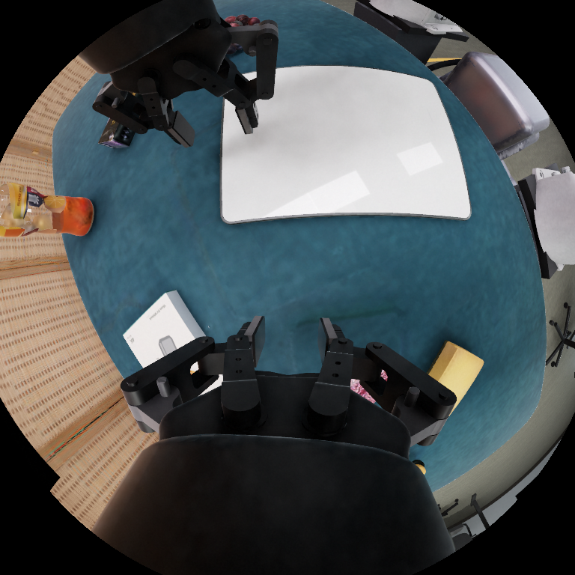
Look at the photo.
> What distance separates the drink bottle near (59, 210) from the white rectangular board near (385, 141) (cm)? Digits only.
43.7
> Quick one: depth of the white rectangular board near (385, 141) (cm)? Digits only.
18.7
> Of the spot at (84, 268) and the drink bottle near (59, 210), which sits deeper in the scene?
spot at (84, 268)
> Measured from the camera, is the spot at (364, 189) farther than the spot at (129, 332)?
nope
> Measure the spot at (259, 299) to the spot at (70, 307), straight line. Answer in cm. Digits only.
68.7
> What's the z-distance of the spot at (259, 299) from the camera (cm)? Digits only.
23.0
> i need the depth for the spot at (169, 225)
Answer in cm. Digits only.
22.9
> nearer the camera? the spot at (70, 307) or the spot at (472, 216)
spot at (472, 216)
